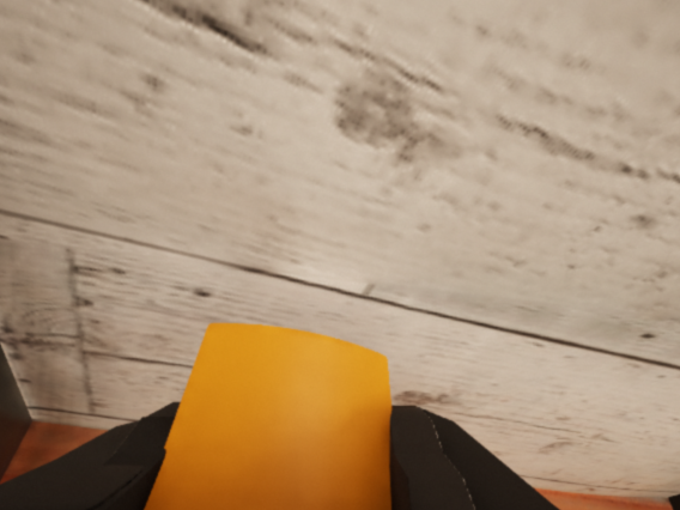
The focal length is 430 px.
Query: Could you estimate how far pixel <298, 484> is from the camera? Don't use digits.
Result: six centimetres
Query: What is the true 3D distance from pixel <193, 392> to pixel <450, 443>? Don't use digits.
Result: four centimetres
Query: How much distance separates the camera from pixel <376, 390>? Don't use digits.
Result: eight centimetres
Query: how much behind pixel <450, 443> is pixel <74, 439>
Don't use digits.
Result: eleven centimetres
